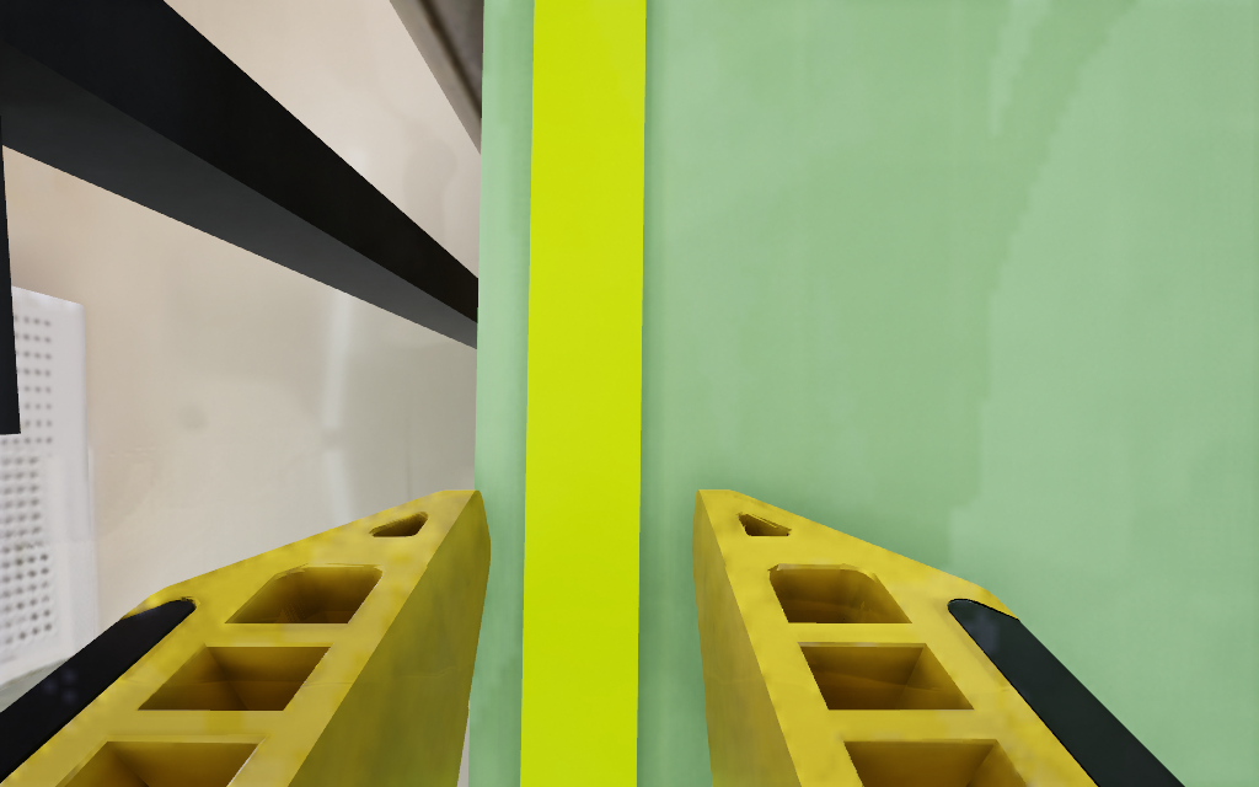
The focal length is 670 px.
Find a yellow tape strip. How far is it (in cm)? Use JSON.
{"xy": [587, 585], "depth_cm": 10.7}
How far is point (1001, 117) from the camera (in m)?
0.111
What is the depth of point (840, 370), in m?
0.109
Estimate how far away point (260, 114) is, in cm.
24.3
